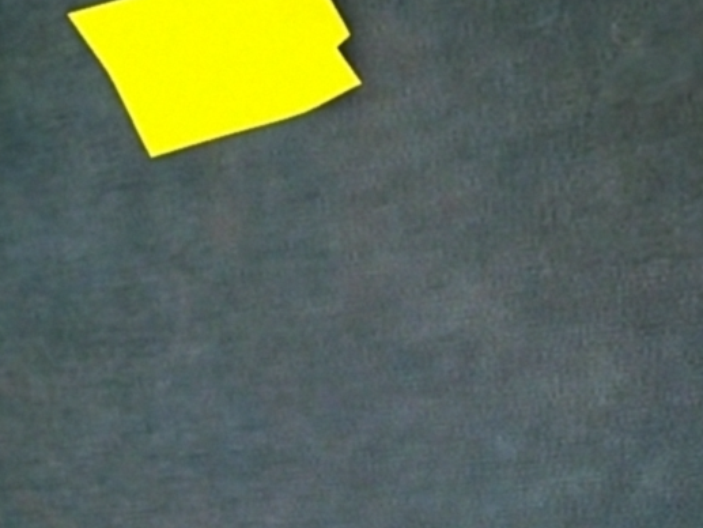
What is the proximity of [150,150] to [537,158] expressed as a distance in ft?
0.366

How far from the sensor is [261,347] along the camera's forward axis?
417 mm

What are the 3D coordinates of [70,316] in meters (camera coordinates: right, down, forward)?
(-0.085, 0.016, 0.412)

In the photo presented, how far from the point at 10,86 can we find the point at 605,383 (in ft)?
0.655

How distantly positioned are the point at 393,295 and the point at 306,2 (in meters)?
0.095

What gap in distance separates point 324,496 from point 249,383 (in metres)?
0.047

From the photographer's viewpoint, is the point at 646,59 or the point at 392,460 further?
the point at 392,460

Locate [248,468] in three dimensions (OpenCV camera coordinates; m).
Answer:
(-0.033, 0.065, 0.434)

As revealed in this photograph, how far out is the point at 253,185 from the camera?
396 mm

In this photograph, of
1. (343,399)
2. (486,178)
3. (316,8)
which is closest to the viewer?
(316,8)

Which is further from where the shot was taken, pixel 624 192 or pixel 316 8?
pixel 624 192

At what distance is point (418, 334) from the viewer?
415mm

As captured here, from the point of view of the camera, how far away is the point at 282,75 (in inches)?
15.01

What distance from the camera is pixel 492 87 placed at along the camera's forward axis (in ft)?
1.261

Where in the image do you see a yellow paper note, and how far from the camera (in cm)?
[259,71], 38.1 cm

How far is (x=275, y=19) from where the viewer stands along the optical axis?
37.0 cm

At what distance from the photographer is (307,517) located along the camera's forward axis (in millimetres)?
442

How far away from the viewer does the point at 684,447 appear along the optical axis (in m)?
0.432
